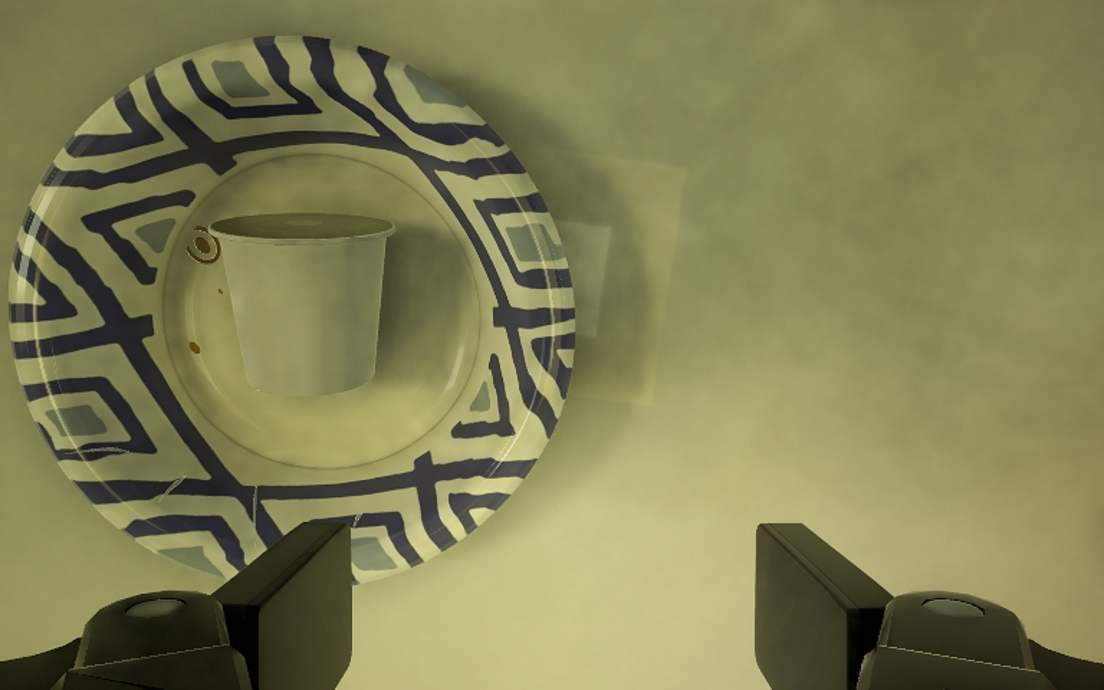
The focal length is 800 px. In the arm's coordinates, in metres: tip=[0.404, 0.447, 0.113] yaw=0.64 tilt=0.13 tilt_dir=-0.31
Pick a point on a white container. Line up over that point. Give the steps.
White container: at (322, 344)
Where the gripper would land: (524, 430)
Gap right in the image ≈ -0.054 m
Gap up in the image ≈ 0.026 m
Image right, in the arm's axes = (cos(yaw), sin(yaw)) = (cos(0.64), sin(0.64)) = (0.802, 0.597)
Image up, in the arm's axes = (-sin(yaw), cos(yaw)) = (-0.597, 0.802)
Move = gap right × image right + gap up × image up = -0.054 × (0.802, 0.597) + 0.026 × (-0.597, 0.802) = (-0.059, -0.011) m
New position = tip + move = (0.404, 0.447) + (-0.059, -0.011) = (0.345, 0.436) m
Distance to move = √((-0.059)² + (-0.011)²) = 0.060 m
Already lined up (within 0.02 m)? 0.060 ≥ 0.02, so no
